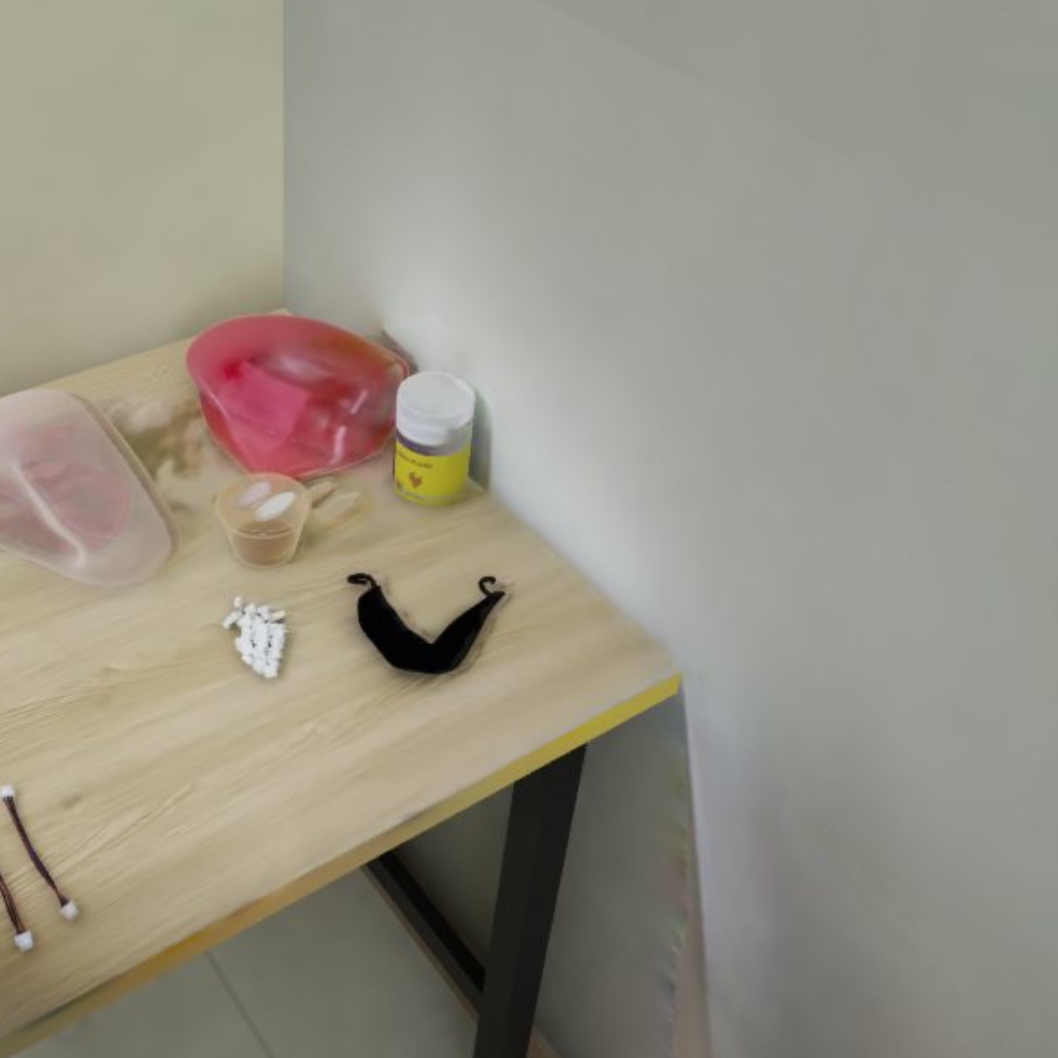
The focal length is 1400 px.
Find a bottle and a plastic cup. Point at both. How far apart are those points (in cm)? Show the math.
Bottle: at (438, 460), depth: about 123.4 cm
Plastic cup: at (253, 501), depth: about 118.4 cm
Offset in the image plane: about 16.3 cm
Depth offset = 123.4 - 118.4 = 5.0 cm
Total distance = sqrt(offset in the image plane^2 + depth offset^2) = sqrt(16.3^2 + 5.0^2) = 17.0 cm
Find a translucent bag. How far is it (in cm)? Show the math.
Pixel: (47, 458)
Edge pixels: (42, 563), (105, 414)
Apparent size = sqrt((105 - 42)^2 + (563 - 414)^2) = 162 px
Actual size: about 13.9 cm
Depth = focal length * actual size / apparent size = 1400 * 13.9 / 162 = 120.1 cm
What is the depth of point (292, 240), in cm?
145.6
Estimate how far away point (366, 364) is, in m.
1.286
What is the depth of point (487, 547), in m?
1.223
